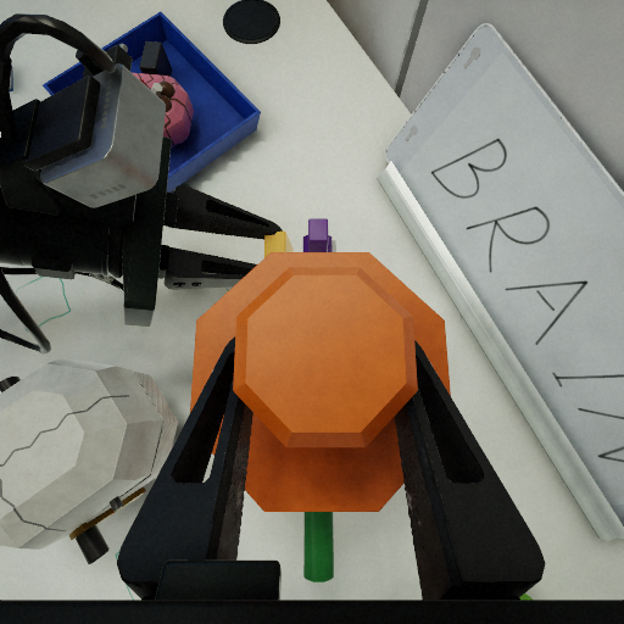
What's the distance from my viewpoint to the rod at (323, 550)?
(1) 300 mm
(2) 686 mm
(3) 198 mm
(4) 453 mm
(3) 198 mm
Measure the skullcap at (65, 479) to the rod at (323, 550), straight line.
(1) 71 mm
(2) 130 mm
(2) 130 mm
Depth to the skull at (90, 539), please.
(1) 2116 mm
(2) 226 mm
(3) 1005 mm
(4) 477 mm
(2) 226 mm
